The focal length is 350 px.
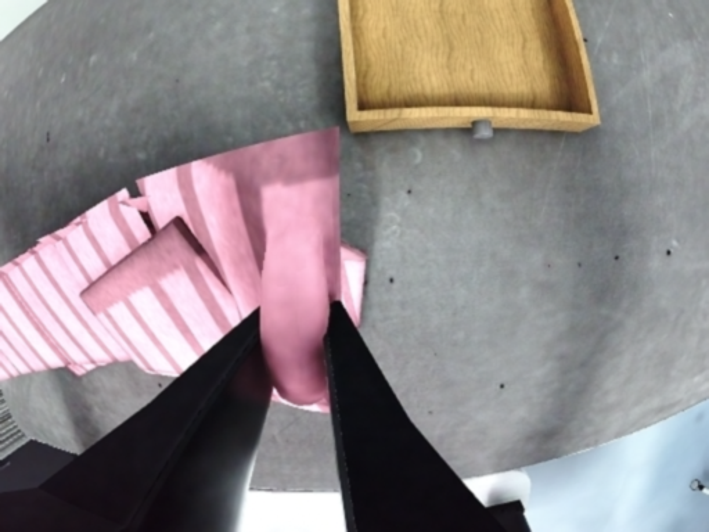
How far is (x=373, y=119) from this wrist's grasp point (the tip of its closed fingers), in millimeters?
225

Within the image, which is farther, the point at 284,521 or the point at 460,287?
the point at 284,521

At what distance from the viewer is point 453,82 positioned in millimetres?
283

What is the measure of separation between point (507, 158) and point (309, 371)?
30.2 cm

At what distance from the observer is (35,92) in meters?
0.316

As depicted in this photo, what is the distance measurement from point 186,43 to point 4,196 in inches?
15.42

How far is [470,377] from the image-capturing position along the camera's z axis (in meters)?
0.326

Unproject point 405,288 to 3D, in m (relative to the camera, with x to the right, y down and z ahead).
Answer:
(0.046, 0.021, 0.318)

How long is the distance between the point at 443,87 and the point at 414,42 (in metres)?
0.054

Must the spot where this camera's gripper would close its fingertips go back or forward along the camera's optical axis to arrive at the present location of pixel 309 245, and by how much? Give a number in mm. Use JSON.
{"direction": "back", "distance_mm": 17}

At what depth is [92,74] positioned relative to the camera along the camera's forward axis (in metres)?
0.308

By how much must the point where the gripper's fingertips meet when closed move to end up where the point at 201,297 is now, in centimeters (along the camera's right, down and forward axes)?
(-3.9, -0.2, 2.8)

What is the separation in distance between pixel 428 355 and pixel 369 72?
0.274 meters

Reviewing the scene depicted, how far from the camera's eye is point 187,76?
0.992 feet

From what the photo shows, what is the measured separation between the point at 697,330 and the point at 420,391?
1.290 feet

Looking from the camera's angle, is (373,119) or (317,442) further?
(317,442)

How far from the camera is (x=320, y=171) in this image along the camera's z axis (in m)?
0.067

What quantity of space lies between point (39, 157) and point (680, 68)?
86.6 cm

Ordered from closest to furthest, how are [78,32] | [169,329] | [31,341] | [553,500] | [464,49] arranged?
1. [169,329]
2. [31,341]
3. [464,49]
4. [78,32]
5. [553,500]

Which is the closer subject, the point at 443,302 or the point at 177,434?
the point at 177,434

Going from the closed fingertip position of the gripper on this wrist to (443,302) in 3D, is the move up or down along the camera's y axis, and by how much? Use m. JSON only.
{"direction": "down", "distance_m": 0.021}

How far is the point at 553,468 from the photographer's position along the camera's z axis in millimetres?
1140

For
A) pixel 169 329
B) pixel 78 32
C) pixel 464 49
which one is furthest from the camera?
pixel 78 32

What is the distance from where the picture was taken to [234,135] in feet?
1.012

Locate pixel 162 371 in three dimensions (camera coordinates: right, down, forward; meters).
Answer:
(-0.100, 0.055, 0.158)

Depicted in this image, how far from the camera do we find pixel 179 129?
311mm

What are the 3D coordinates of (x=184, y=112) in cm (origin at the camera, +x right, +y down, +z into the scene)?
(-17.6, -15.9, 30.8)
